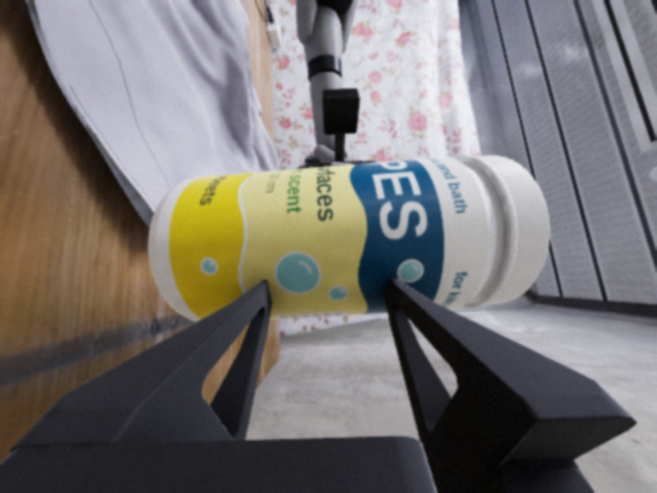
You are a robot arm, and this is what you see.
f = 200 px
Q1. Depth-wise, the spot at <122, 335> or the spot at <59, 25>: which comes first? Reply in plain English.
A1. That would be the spot at <59, 25>.

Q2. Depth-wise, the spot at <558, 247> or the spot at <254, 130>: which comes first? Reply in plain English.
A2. That would be the spot at <254, 130>.

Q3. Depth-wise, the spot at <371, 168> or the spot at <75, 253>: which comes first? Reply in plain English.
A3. That would be the spot at <371, 168>.

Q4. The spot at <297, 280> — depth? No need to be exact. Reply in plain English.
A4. About 11 centimeters.

